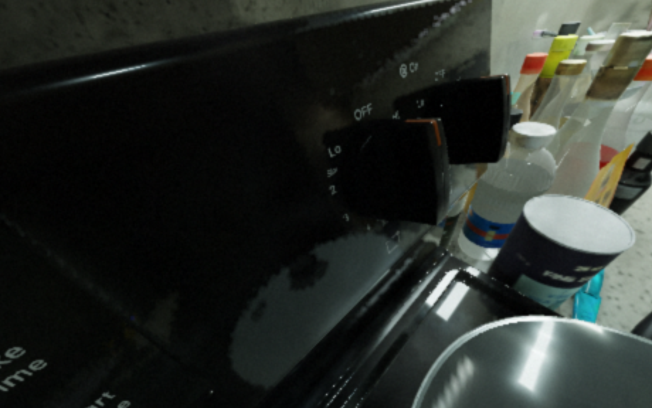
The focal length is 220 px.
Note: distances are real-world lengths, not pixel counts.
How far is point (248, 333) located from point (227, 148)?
77mm

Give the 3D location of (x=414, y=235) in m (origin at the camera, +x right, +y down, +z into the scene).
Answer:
(0.066, 0.024, 0.159)

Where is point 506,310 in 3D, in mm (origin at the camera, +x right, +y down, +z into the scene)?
(216, 128, 249)

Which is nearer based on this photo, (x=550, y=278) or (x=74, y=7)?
(x=74, y=7)

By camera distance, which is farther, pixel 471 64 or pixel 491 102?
pixel 471 64

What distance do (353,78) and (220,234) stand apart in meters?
0.087

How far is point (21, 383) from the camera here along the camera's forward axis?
0.203ft

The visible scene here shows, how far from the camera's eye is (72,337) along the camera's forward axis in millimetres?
66

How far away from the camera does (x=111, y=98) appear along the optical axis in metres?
0.060

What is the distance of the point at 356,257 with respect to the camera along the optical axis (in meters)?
0.126

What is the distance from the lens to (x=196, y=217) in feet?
0.249

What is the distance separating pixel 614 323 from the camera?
260mm

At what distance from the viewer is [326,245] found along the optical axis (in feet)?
0.365

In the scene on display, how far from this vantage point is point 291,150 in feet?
0.298

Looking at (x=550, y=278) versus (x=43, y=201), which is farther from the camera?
(x=550, y=278)

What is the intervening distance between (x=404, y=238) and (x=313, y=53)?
4.74 inches

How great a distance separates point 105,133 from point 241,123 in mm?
35
